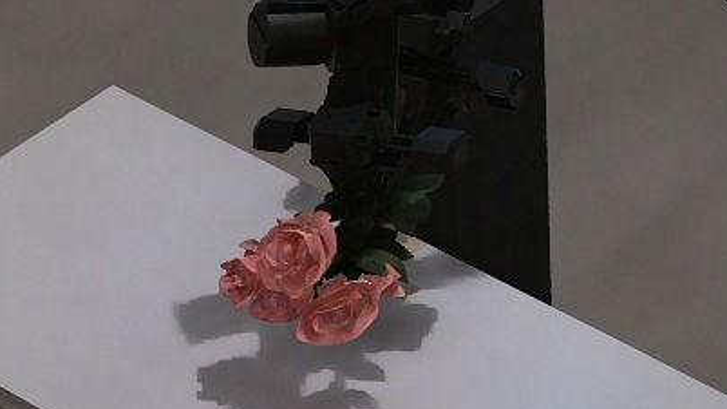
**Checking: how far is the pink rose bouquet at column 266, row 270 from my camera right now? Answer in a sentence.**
I'd estimate 3.93 metres.

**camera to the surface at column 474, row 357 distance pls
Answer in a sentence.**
I'd estimate 4.02 metres.

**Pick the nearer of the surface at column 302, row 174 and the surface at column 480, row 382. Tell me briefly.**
The surface at column 480, row 382, I think.

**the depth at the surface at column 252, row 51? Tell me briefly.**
Depth: 3.95 metres.

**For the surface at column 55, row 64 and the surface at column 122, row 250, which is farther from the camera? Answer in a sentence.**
My answer is the surface at column 55, row 64.

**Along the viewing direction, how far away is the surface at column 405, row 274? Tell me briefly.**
Depth: 3.96 metres.

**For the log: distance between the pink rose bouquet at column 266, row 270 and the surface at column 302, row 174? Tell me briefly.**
Approximately 1.58 metres.

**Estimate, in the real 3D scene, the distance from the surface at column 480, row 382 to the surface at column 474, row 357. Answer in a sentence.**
My estimate is 0.04 metres.

